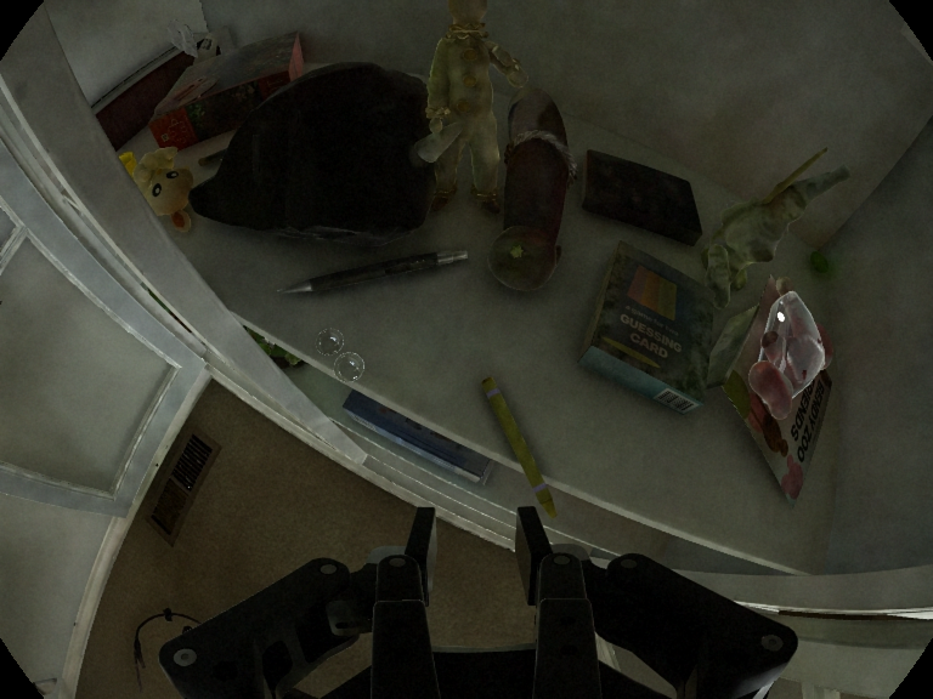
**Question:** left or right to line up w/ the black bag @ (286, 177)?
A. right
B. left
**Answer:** B. left

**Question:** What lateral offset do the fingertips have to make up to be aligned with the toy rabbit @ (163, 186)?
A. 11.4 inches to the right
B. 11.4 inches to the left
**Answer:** B. 11.4 inches to the left

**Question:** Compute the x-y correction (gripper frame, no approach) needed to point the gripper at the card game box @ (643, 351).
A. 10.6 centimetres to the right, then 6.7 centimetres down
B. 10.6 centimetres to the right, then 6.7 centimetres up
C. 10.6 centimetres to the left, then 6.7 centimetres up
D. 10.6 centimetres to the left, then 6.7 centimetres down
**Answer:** B. 10.6 centimetres to the right, then 6.7 centimetres up

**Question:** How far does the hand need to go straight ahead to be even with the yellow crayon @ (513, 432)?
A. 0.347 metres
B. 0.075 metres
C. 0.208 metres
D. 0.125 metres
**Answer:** B. 0.075 metres

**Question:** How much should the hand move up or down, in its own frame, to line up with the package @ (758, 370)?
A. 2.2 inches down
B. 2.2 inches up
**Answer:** B. 2.2 inches up

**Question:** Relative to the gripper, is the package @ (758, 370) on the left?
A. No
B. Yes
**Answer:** A. No

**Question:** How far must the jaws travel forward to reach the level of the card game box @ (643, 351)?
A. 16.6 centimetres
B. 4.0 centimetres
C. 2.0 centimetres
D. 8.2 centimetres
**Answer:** D. 8.2 centimetres

